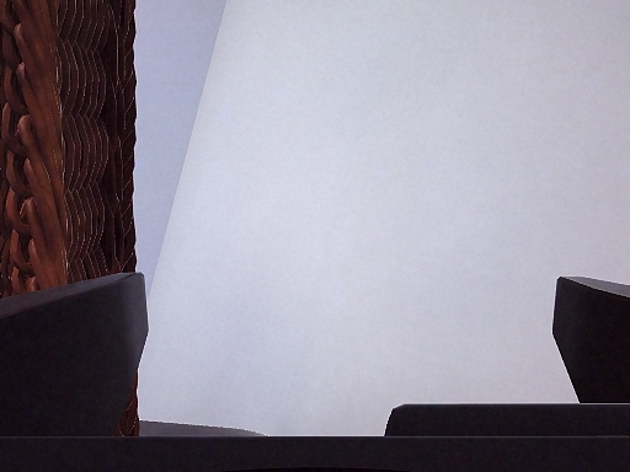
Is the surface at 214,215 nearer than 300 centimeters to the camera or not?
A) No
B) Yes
B)
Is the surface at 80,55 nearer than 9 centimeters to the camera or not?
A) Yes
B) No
B)
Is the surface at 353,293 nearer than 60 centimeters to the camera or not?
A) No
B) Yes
A)
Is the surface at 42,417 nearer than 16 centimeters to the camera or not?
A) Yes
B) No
A)
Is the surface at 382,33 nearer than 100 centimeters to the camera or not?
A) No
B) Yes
B)
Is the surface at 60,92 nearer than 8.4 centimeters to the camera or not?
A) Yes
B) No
B)
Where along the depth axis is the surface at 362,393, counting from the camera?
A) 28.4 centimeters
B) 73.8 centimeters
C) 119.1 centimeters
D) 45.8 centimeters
B)
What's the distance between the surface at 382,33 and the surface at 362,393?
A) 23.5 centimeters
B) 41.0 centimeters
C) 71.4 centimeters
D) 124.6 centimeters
B)
